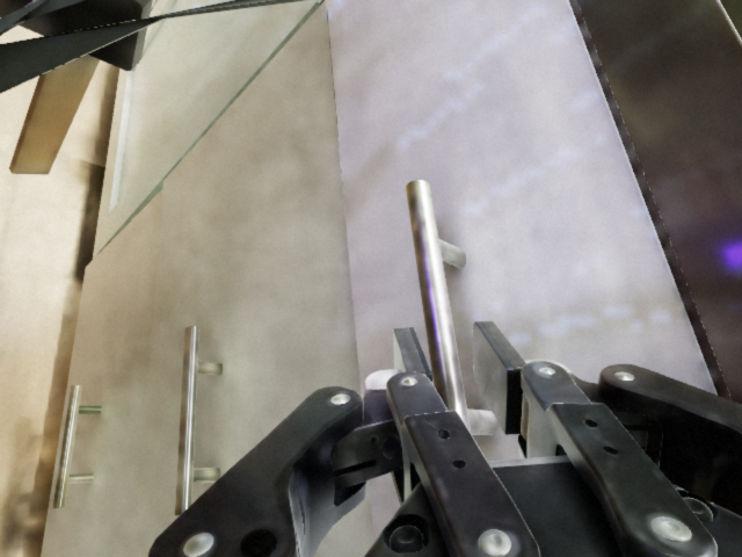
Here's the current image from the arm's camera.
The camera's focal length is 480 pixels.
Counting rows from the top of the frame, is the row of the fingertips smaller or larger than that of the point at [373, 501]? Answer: smaller
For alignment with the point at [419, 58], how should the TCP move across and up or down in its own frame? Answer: right by 1.2cm, then up by 11.7cm
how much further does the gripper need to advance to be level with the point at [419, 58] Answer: 14.8cm
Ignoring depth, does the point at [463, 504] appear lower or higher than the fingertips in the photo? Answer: lower
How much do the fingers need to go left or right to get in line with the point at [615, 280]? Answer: right by 6.4cm
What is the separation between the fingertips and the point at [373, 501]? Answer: 10.7cm
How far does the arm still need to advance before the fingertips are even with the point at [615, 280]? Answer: 0.5cm
